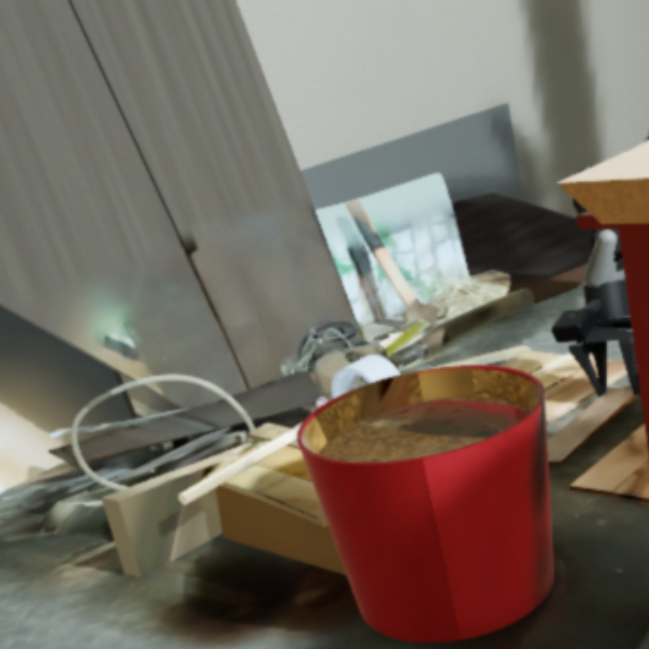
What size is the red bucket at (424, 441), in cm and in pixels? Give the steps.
Physical span ≈ 20.3 cm
Edge pixels: (324, 513), (549, 496)
Span in pixels = √((549 − 324)² + (513 − 496)²) = 226 px
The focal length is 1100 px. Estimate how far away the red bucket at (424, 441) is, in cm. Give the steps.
Depth = focal length × physical span ÷ span in pixels = 1100 × 20.3 ÷ 226 = 98.8 cm
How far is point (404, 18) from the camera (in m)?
2.12
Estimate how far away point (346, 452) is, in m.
1.03
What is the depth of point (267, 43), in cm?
187.1
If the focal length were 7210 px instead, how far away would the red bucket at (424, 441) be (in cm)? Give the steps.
Depth = focal length × physical span ÷ span in pixels = 7210 × 20.3 ÷ 226 = 647.6 cm
